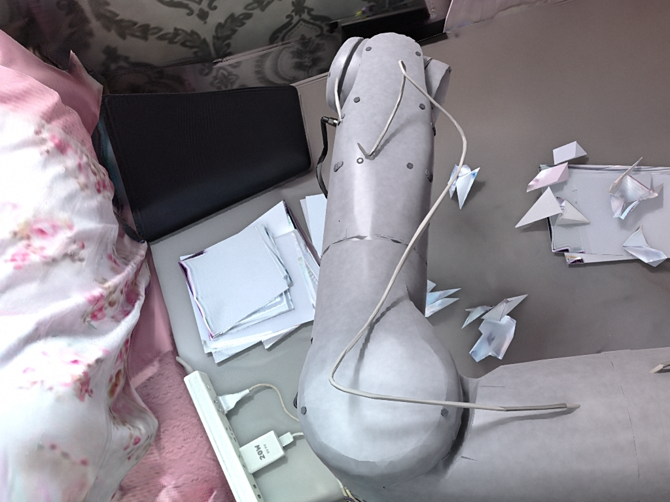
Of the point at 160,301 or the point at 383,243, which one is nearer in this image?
the point at 383,243

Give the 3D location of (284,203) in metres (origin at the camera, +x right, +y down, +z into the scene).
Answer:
(-0.080, -0.076, 1.016)

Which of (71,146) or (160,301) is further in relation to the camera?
(160,301)

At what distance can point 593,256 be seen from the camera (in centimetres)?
96.3

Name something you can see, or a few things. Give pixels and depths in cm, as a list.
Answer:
- folded paper bird (496, 337): 90.1 cm
- white charger (264, 445): 85.6 cm
- black slab (171, 153): 103.4 cm
- white power strip (212, 414): 85.5 cm

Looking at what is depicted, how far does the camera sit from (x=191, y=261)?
0.96m

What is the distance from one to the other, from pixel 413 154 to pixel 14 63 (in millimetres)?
624

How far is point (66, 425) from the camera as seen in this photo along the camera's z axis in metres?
0.68

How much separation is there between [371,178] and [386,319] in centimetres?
12.3

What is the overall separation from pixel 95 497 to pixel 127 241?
372 millimetres

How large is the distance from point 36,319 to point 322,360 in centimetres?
45.5

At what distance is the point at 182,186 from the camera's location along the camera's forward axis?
101.0 cm

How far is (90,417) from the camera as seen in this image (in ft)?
2.30

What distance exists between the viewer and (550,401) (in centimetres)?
35.5

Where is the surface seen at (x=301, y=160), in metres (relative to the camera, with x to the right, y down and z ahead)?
(-0.055, -0.147, 1.026)

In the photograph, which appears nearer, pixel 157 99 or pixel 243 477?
pixel 243 477

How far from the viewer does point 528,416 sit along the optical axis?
0.35 meters

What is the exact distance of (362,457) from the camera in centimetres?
35.3
